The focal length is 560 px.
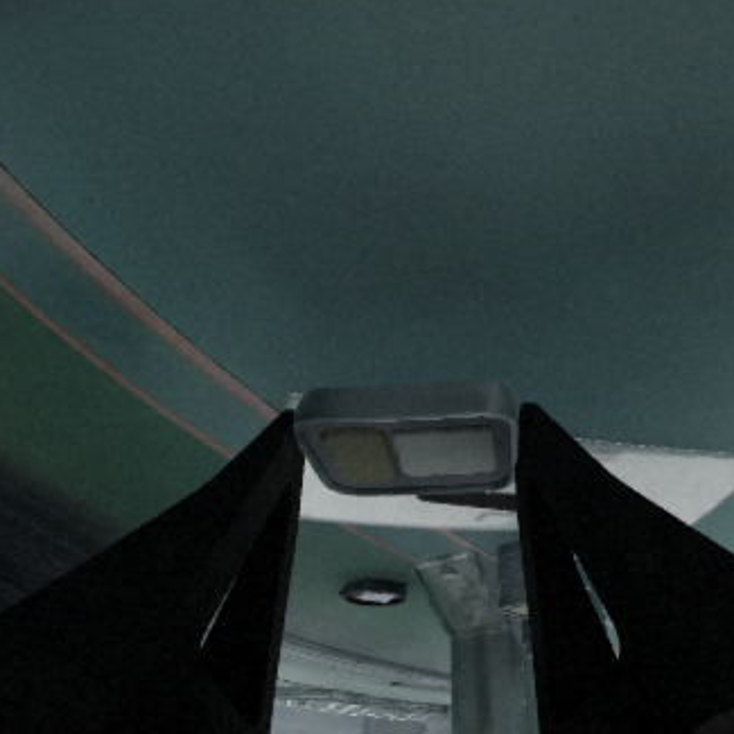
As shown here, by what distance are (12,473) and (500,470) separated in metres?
0.300

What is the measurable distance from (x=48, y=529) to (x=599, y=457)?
372 mm

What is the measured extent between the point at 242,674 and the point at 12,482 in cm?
29.1

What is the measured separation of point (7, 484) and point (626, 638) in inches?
14.33

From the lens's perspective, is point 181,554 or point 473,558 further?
point 473,558

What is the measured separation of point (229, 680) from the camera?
0.293ft

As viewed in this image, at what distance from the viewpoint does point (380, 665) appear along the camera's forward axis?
2.033 ft

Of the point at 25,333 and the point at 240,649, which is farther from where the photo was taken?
the point at 25,333

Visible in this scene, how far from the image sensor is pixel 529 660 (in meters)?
0.305

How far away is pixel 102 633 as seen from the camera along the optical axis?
0.163ft

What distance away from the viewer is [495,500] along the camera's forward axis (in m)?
0.236

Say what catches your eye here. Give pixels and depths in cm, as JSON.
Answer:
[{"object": "grey rounded rectangular case", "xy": [414, 441], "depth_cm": 10.8}]

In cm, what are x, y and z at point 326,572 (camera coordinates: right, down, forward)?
(-2.8, 13.6, 35.0)

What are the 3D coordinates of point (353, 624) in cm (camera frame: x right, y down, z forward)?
(-1.5, 23.4, 47.0)

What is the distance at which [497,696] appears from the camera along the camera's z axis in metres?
0.278

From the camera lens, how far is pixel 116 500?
292 millimetres

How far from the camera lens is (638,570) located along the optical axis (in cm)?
5.5

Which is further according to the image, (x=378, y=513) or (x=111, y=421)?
(x=378, y=513)
